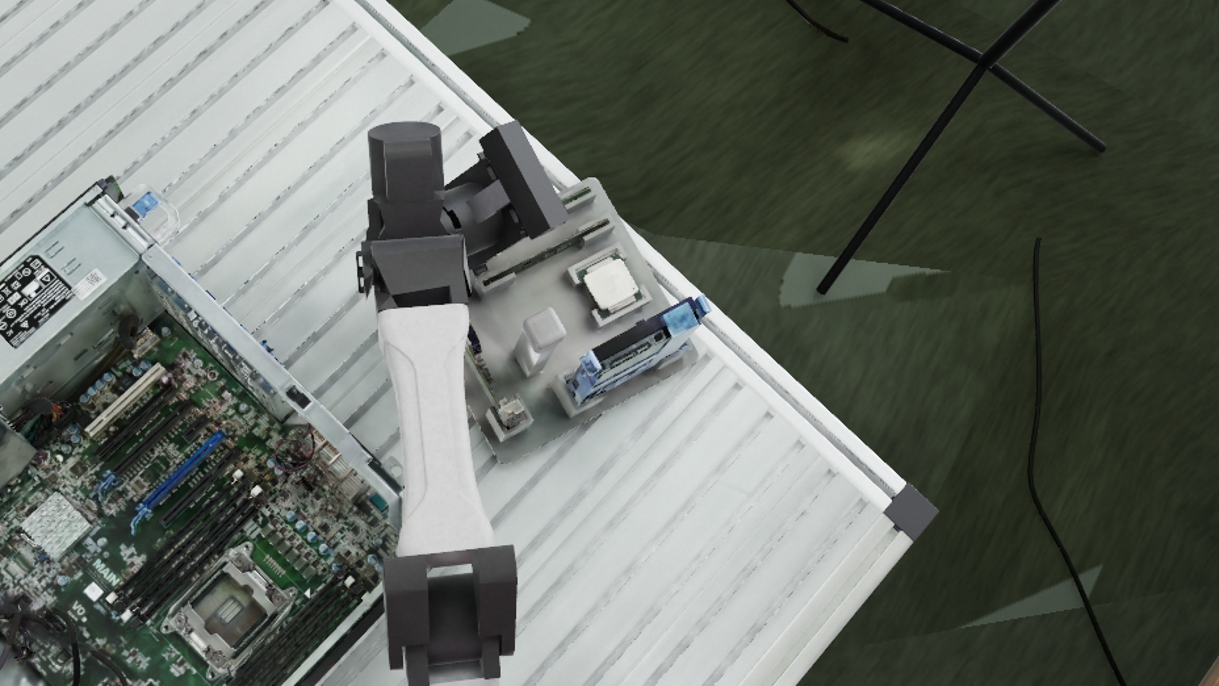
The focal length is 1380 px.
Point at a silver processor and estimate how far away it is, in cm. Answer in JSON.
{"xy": [614, 281], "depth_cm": 131.7}
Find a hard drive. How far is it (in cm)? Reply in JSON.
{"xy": [627, 354], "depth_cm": 116.7}
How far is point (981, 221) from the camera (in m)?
2.32
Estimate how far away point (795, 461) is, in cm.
131.3
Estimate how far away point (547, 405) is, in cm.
129.1
